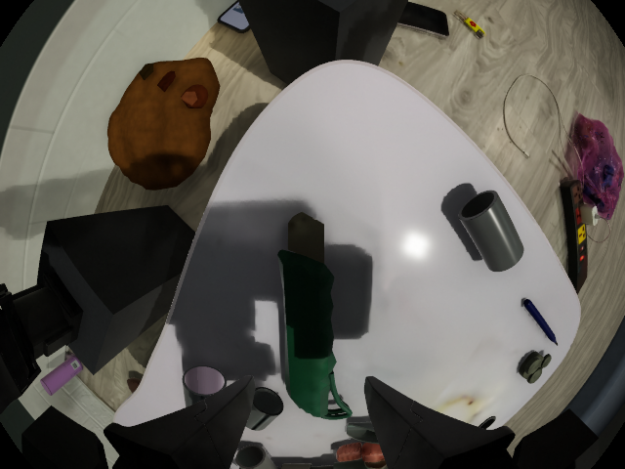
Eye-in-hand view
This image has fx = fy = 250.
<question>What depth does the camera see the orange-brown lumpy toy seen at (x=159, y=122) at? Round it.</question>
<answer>The orange-brown lumpy toy seen at (x=159, y=122) sits about 12 inches away.</answer>
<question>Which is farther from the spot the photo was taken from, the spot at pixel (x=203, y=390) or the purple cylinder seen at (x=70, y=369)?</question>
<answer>I think the purple cylinder seen at (x=70, y=369).</answer>
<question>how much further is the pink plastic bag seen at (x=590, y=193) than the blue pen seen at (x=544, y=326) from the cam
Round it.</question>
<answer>Close to 7 inches.</answer>
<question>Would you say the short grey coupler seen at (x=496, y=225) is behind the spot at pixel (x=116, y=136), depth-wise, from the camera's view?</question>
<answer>No</answer>
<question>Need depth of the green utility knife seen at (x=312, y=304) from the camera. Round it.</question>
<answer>I'd estimate 6 inches.</answer>
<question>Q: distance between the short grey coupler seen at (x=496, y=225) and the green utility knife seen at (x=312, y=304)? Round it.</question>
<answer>5 inches or so.</answer>
